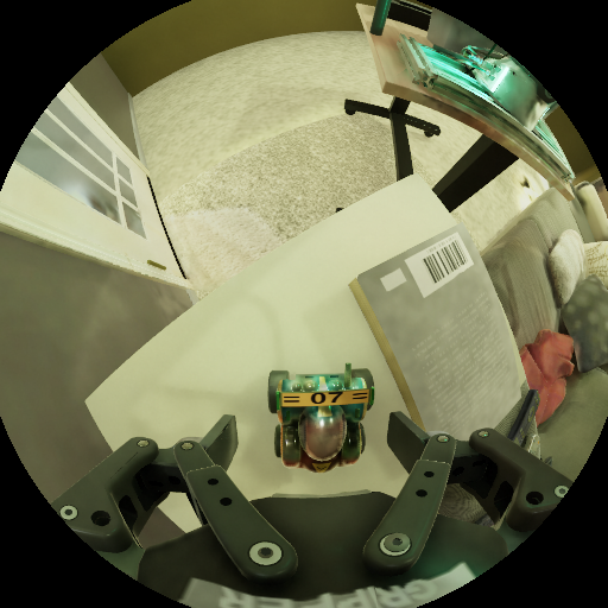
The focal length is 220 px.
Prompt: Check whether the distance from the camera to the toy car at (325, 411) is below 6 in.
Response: Yes.

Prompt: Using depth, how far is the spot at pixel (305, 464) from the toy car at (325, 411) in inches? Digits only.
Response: 1.9

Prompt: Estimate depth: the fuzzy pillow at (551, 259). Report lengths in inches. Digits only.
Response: 20.8

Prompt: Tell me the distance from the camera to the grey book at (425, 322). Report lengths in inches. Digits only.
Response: 4.9

